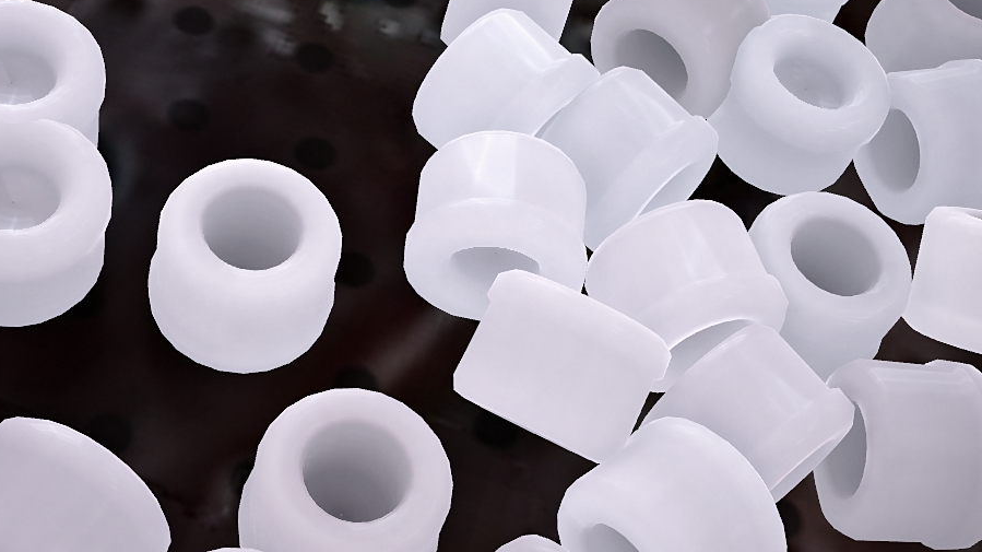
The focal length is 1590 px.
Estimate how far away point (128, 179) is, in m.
0.217
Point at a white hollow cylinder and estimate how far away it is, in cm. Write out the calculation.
Location: (520, 363)
Edges: (479, 324), (643, 406)
Span in pixels = √((643 − 479)² + (406 − 324)²) = 183 px
Physical span ≈ 2.2 cm
Depth = focal length × physical span ÷ span in pixels = 1590 × 2.2 ÷ 183 = 19.1 cm
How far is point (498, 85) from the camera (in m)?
0.214
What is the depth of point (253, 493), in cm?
17.8
